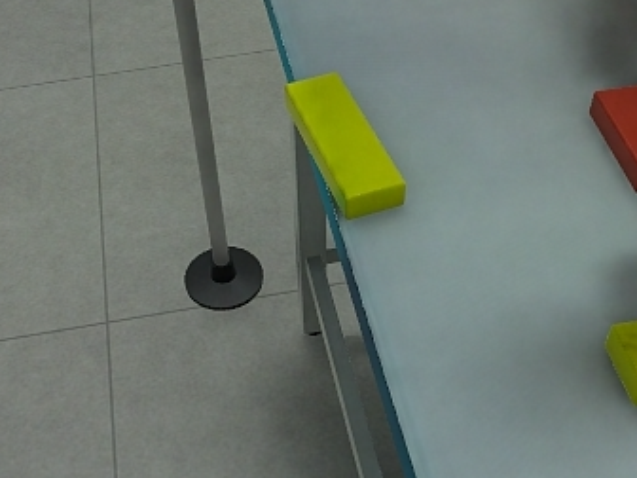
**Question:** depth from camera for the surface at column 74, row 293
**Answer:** Approximately 1.35 meters

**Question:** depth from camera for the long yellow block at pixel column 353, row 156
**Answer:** Approximately 0.43 meters

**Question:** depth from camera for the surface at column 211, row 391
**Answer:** Approximately 1.23 meters

